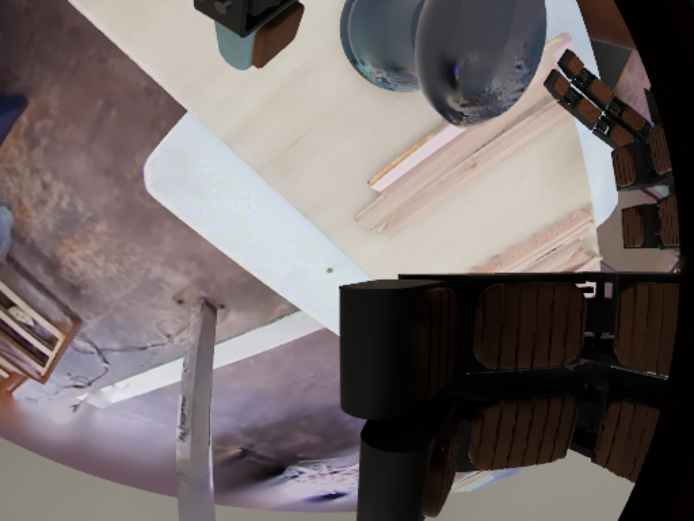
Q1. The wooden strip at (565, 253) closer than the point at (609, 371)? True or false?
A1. false

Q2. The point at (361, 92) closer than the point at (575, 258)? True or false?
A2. true

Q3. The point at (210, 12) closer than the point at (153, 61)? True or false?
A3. true

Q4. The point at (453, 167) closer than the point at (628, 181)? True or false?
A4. false

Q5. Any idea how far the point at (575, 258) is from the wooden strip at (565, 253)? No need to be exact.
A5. My estimate is 0.07 m.

